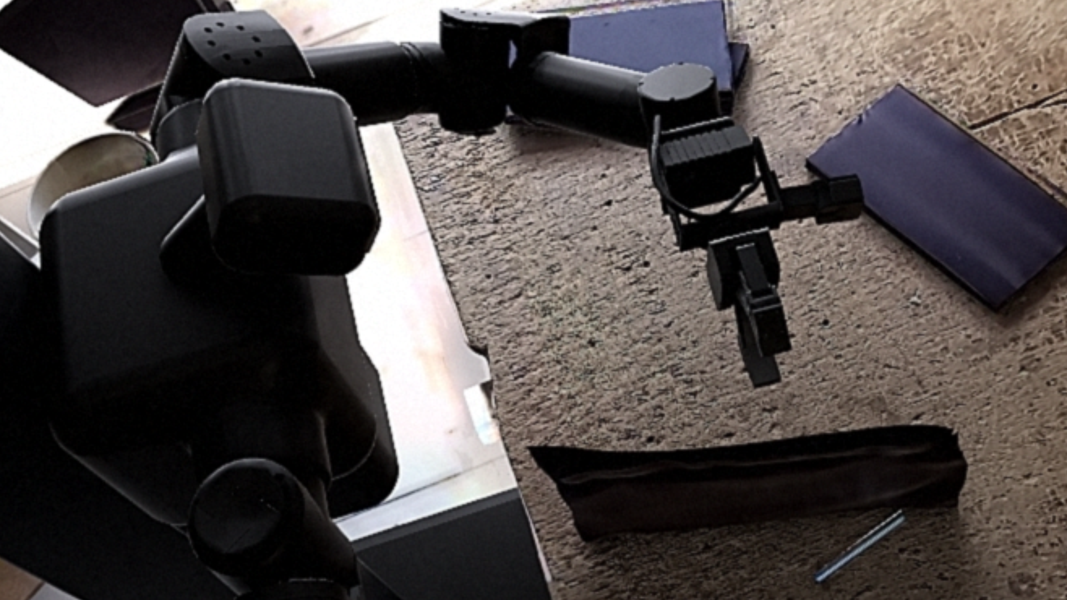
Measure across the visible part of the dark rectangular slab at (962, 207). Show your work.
True span: about 31.8 cm
Edge pixels: (851, 121), (1046, 272)
Span in pixels = sqrt((1046 - 851)^2 + (272 - 121)^2) = 247 px
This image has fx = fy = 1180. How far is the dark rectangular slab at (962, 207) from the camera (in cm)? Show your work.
Depth = focal length * true span / span in pixels = 1180 * 31.8 / 247 = 151.9 cm
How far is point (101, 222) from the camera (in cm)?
96.2
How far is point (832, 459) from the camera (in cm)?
118.9
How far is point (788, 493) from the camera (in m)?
1.27
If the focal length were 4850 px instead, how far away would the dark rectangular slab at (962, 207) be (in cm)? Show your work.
Depth = focal length * true span / span in pixels = 4850 * 31.8 / 247 = 624.4 cm
